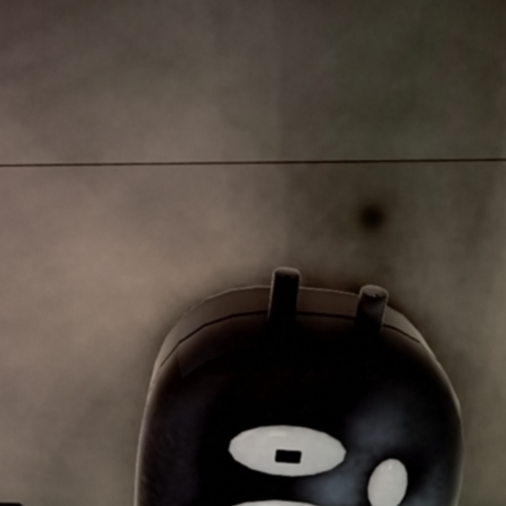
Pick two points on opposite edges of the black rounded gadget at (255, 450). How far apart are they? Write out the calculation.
Actual size ≈ 5.1 cm
Edges: (137, 450), (464, 450)
Size in the image = 464 - 137 = 327 px
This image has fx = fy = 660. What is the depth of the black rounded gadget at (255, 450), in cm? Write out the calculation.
Distance from the camera = focal length × actual size / size in the image = 660 × 5.1 / 327 = 10.3 cm
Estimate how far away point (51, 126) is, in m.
0.11
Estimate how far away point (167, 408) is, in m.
0.10
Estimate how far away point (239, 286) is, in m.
0.12
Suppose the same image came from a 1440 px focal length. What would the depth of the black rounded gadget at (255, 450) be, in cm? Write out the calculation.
Distance from the camera = focal length × actual size / size in the image = 1440 × 5.1 / 327 = 22.5 cm
